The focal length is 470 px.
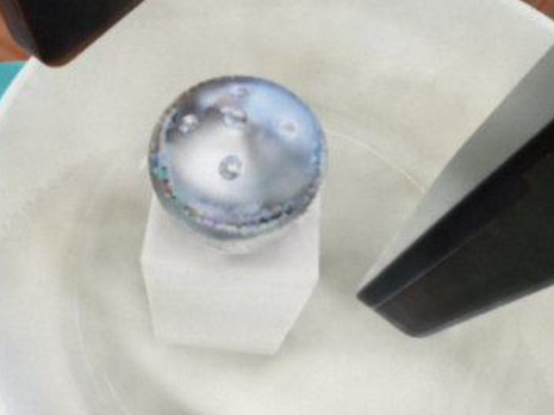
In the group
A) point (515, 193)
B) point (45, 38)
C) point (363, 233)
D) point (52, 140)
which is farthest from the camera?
point (363, 233)

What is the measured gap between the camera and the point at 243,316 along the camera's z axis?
0.305 ft

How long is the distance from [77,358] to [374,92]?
4.31 inches

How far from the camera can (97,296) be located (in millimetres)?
123

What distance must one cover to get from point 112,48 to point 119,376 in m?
0.081

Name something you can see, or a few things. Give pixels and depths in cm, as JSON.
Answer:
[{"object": "white shaker", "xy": [209, 176], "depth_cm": 5.9}]

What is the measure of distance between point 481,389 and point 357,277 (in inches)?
1.51

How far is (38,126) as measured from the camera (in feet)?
0.299

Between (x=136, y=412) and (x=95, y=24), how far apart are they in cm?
9.4

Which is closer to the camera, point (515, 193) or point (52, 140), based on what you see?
point (515, 193)

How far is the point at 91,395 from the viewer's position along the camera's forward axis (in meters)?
0.109

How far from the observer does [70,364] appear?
10.8cm

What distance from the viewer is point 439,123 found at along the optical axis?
139 mm

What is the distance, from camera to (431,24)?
119 mm

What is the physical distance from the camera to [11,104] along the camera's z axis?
0.263 feet

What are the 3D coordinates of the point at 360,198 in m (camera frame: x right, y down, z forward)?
(0.024, -0.003, 0.149)

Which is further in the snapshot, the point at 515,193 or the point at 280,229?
the point at 280,229

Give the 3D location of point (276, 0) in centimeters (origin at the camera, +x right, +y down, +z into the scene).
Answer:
(-0.1, -5.2, 11.8)
